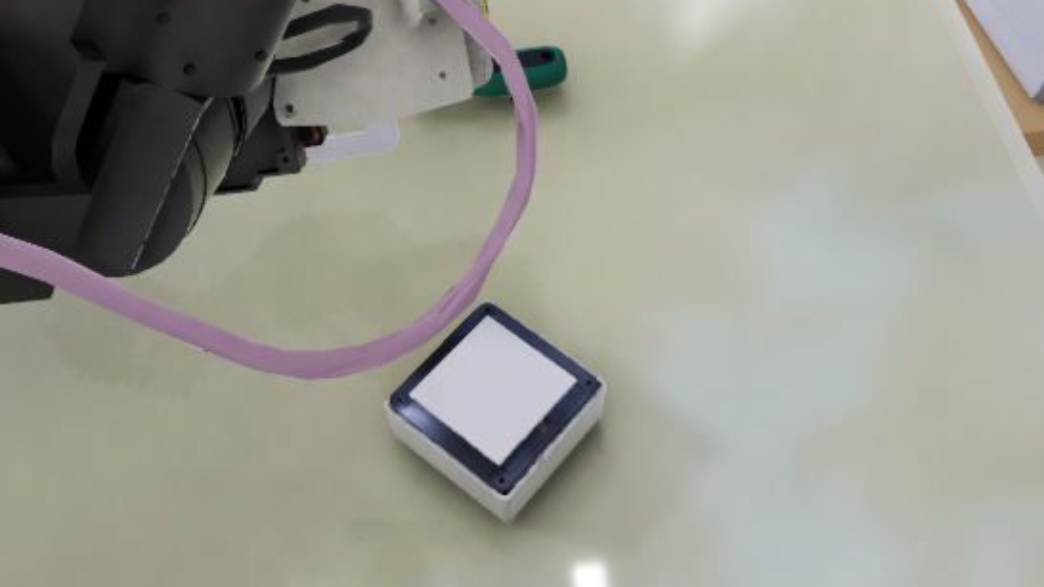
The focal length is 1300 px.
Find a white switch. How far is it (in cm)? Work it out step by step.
Position in the image: (505, 408)
Edges: (430, 353), (563, 459)
Size in the image = sqrt((563 - 430)^2 + (459 - 353)^2) = 170 px
Actual size ≈ 9.1 cm
Distance from the camera = focal length * actual size / size in the image = 1300 * 9.1 / 170 = 69.6 cm
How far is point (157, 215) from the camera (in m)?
0.36
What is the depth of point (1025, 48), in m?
1.74
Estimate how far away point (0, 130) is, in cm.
34.2
